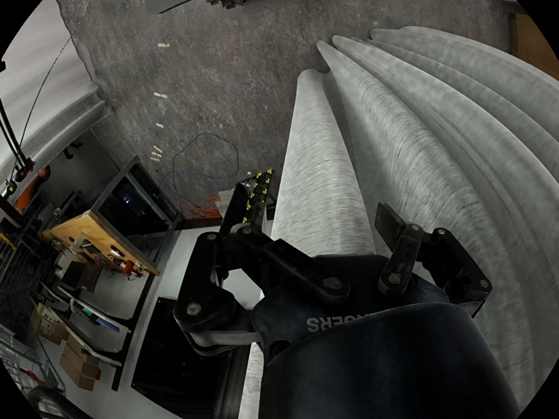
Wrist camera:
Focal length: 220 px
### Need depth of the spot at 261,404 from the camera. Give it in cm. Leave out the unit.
4.1

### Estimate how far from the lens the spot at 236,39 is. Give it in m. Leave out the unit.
1.003

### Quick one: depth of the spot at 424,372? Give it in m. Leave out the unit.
0.025

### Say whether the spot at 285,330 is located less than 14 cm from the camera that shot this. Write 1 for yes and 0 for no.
1

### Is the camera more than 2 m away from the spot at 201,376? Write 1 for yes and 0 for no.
0

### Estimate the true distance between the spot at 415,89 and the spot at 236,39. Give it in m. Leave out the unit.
1.244

